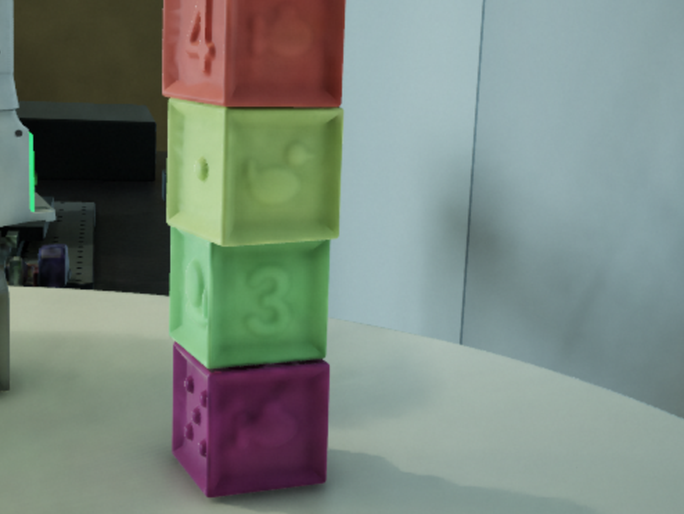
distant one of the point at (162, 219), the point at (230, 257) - The point at (162, 219).
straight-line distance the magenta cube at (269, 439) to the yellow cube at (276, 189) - 10.8 centimetres.
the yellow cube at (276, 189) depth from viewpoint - 45.9 centimetres.
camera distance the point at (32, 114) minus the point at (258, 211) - 128.9 centimetres.
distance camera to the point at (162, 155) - 207.4 centimetres.
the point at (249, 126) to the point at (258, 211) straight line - 3.4 centimetres.
